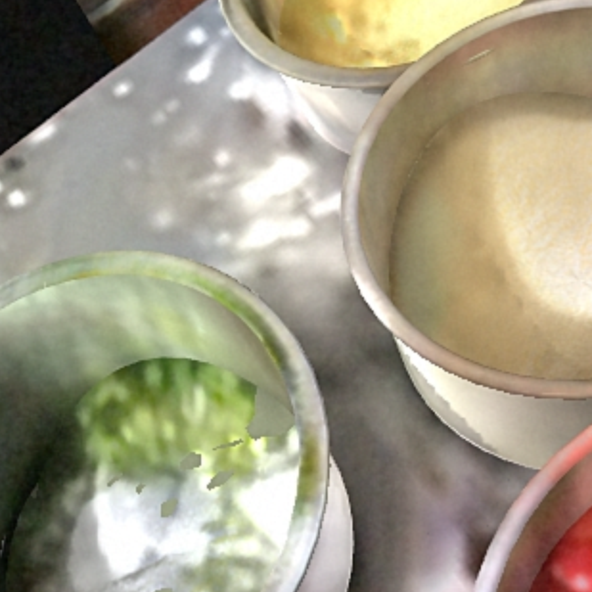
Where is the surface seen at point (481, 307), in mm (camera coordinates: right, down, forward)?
(67, 4, 372)

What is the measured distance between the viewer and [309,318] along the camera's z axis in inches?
15.96

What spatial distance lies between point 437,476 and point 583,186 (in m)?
0.118

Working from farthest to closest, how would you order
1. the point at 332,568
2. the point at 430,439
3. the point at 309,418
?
the point at 430,439 → the point at 332,568 → the point at 309,418

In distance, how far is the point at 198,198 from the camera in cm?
45.0

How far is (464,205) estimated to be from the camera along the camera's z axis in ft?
1.250

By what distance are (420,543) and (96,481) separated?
0.127m

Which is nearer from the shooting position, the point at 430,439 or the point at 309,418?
the point at 309,418

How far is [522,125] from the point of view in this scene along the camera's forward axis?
380mm

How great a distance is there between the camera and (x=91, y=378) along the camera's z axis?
15.23 inches

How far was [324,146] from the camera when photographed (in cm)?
44.5

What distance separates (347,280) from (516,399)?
12.4 cm

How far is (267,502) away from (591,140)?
0.176 m

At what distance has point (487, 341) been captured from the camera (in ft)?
1.188

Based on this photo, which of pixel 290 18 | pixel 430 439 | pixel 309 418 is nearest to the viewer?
pixel 309 418

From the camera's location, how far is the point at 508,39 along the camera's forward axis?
1.162 feet

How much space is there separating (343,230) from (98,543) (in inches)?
5.97

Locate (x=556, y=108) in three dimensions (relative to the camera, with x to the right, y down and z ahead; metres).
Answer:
(0.094, -0.067, 0.380)

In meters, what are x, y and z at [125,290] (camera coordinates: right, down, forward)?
(-0.056, -0.002, 0.343)

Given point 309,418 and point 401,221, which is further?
point 401,221

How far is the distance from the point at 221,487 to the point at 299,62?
15.5 centimetres

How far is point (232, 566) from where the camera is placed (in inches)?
14.12
